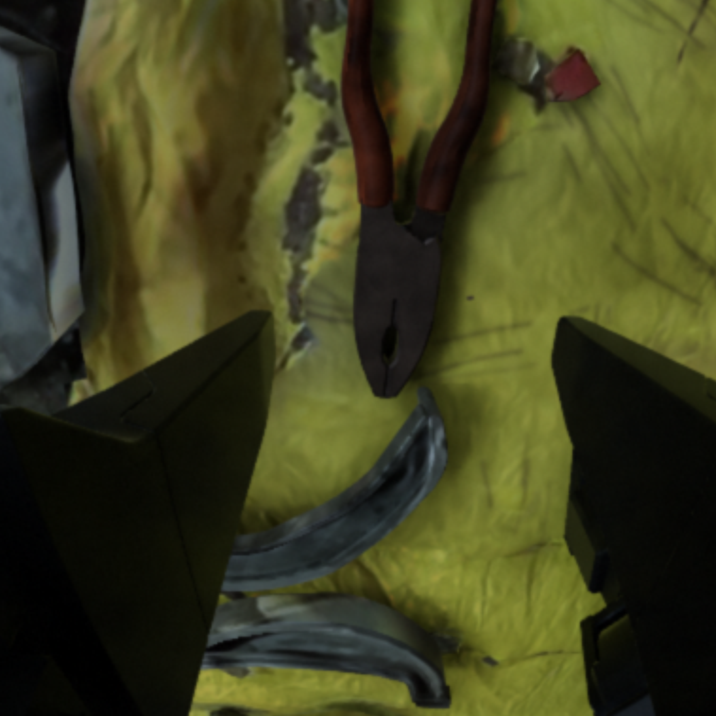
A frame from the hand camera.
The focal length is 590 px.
**Question:** Find the depth of the red handled pliers at pixel 410,250. Round it.
**Answer:** 0.21m

**Question:** What is the true 3D distance from the dark grey curved scrap at pixel 397,645 to the spot at 369,322? Round it.
**Answer:** 0.17m

**Question:** Which one is deeper in the image, the spot at 656,384 or the dark grey curved scrap at pixel 397,645?
**Answer:** the dark grey curved scrap at pixel 397,645

**Question:** Is the distance from the camera to the spot at 369,322 smaller than the distance from the camera to the spot at 255,597?
**Answer:** yes

**Question:** depth check: the spot at 23,439 vs the spot at 382,664, which is farther
**Answer:** the spot at 382,664

**Question:** Camera-to-spot at 68,161 range? Round it.
**Answer:** 0.17m

